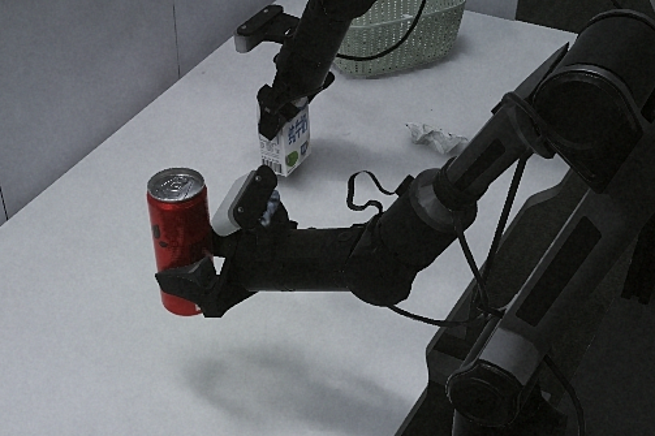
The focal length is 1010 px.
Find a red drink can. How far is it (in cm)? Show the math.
Location: (184, 188)
Endpoints: (150, 221), (209, 213)
Size in the image = √((209 − 150)² + (221 − 213)²) = 60 px
Real size ≈ 5.6 cm
Distance = focal length × real size / size in the image = 1010 × 5.6 / 60 = 94.3 cm
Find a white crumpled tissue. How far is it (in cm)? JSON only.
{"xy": [430, 132], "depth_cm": 137.6}
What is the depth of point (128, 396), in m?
1.087
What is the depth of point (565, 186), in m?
2.525
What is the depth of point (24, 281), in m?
1.235
